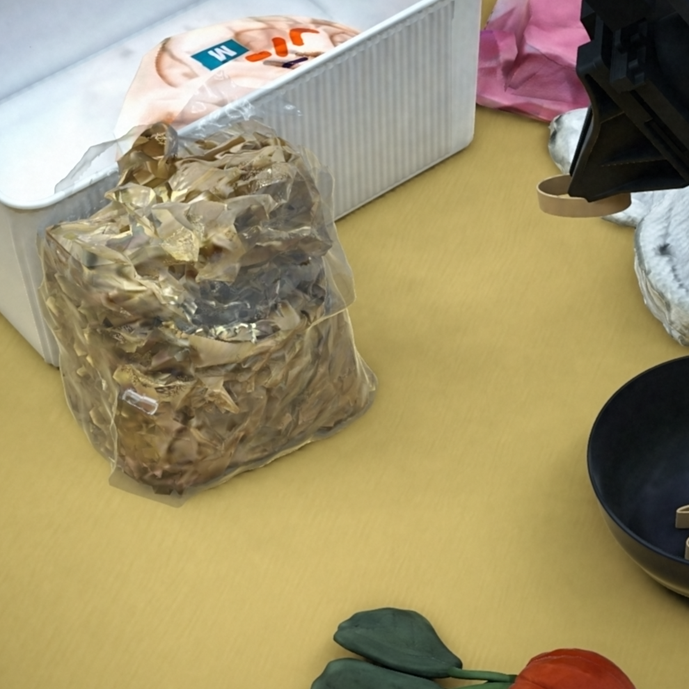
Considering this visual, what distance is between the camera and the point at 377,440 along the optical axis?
62.07 inches

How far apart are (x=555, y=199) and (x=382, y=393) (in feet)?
0.86

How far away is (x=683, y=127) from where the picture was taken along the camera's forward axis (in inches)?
50.87

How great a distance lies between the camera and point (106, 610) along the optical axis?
1.49 m

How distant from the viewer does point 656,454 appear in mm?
1535

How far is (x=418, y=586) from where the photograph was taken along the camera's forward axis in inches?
58.80

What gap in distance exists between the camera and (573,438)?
1568 mm

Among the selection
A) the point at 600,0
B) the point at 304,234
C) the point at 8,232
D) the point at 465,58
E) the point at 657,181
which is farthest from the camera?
the point at 465,58

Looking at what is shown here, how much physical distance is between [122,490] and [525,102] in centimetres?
43.5

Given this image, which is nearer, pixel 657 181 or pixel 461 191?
pixel 657 181

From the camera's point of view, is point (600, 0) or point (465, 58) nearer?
point (600, 0)

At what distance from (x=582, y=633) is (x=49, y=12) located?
64.3 centimetres

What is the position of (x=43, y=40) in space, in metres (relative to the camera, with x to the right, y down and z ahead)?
(-0.220, -0.222, 1.817)

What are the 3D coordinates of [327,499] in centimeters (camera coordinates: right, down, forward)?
(-1.1, 9.6, 154.5)

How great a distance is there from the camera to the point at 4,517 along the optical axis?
154.9 centimetres

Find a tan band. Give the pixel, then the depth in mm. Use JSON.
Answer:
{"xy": [550, 185], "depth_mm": 1398}

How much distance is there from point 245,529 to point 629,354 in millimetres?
282

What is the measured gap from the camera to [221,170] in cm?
145.0
